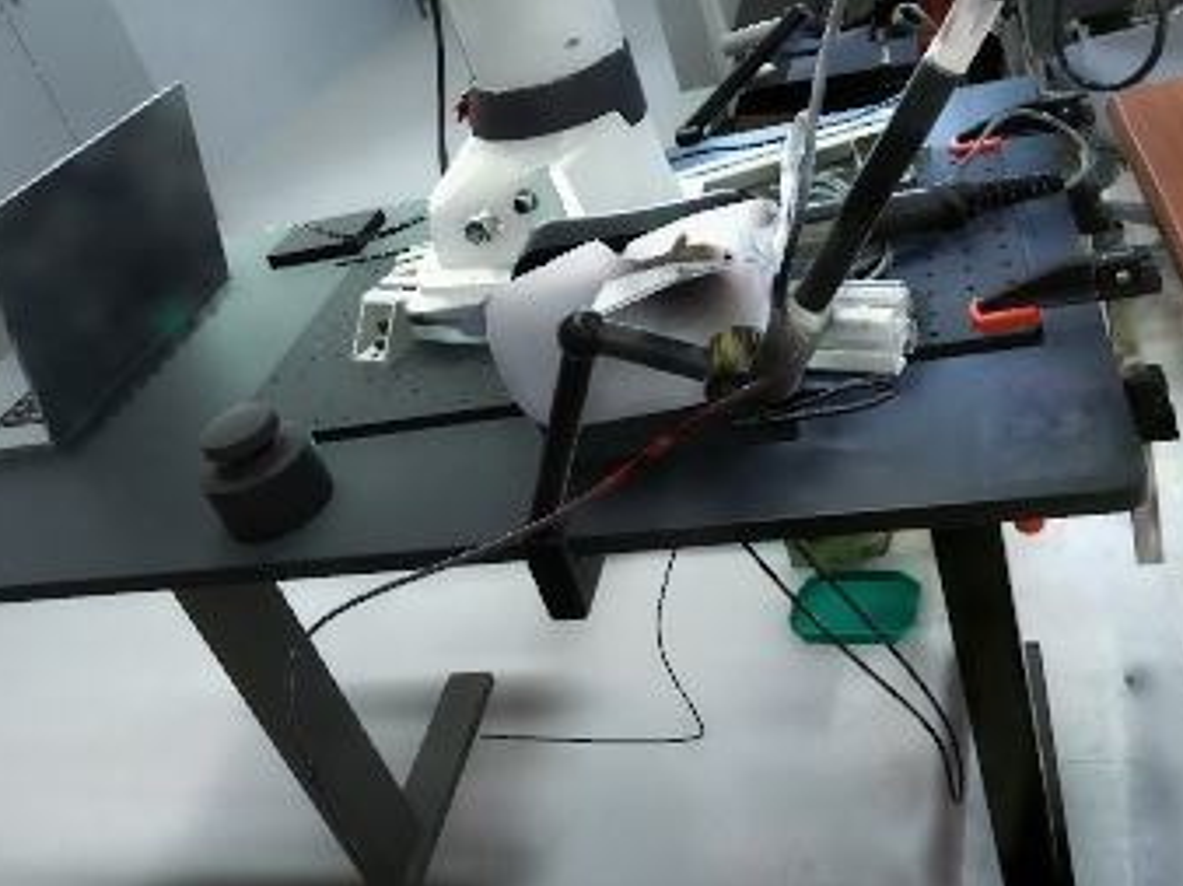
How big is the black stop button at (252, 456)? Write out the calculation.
Physical size ≈ 9.3 cm
Opposite edges: (227, 411), (293, 531)
Size in the image = √((293 - 227)² + (531 - 411)²) = 137 px
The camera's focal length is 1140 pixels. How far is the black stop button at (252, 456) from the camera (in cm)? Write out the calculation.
Depth = focal length × physical size / size in the image = 1140 × 9.3 / 137 = 77.4 cm
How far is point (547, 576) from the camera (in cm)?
67.8
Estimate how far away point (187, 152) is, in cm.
113.0
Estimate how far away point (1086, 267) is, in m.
0.682
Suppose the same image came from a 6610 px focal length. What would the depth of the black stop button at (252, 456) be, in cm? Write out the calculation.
Depth = focal length × physical size / size in the image = 6610 × 9.3 / 137 = 448.7 cm
